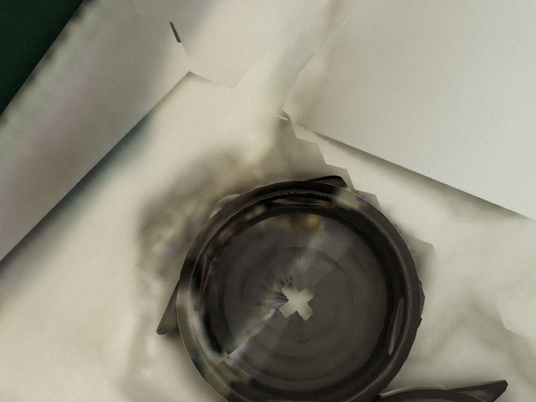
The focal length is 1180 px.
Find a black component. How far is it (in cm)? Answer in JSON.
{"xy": [357, 276], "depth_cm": 22.8}
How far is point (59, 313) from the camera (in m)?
0.227
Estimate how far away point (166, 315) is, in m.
0.228
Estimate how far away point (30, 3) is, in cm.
23.5
